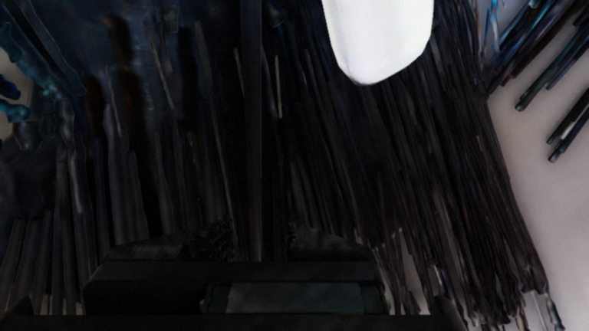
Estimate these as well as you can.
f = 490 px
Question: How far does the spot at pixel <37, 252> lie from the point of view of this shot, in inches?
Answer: ~9.4 inches

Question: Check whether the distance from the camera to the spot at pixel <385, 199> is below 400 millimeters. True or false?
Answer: true

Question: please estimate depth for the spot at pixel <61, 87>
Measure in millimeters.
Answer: ~208 millimeters

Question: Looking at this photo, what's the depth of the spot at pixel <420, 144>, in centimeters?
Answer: ~23.1 centimeters

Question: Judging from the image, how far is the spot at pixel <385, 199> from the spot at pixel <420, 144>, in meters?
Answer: ~0.032 meters

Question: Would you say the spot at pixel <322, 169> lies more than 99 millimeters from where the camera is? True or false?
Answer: true

